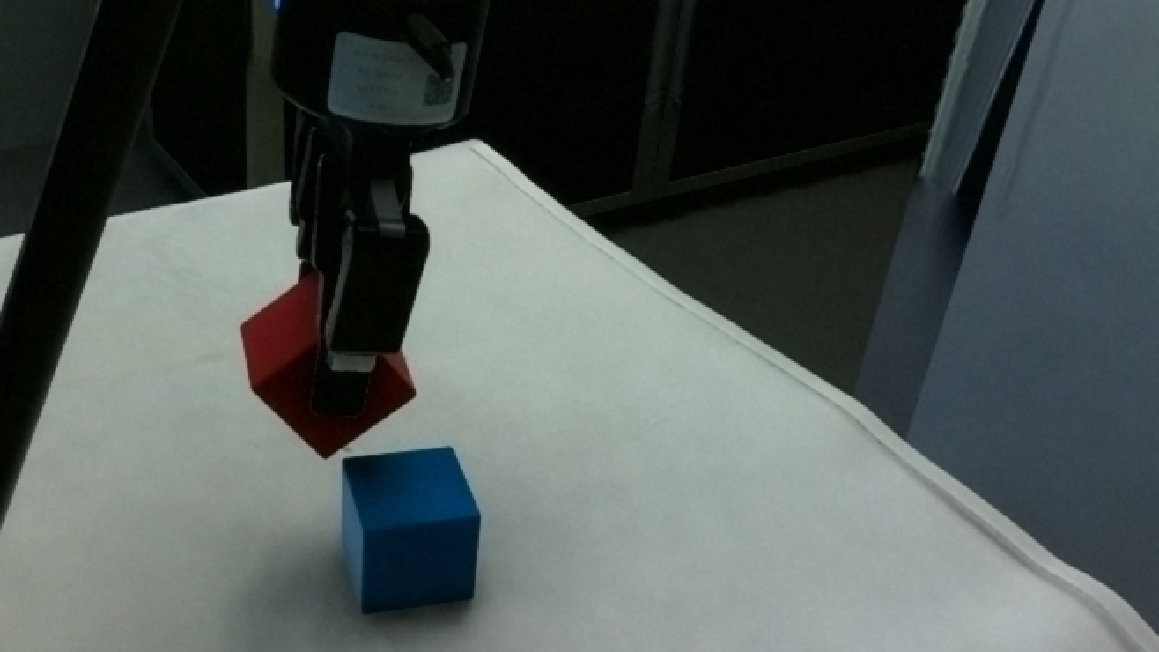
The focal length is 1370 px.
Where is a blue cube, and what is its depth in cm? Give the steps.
Location: (390, 527)
Endpoints: (402, 451), (419, 607)
Size in pixels = √((419 − 402)² + (607 − 451)²) = 157 px
True size ≈ 6.8 cm
Distance from the camera = focal length × true size / size in pixels = 1370 × 6.8 / 157 = 59.3 cm
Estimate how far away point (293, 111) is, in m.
1.963
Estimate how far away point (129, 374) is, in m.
0.719
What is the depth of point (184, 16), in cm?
216.3
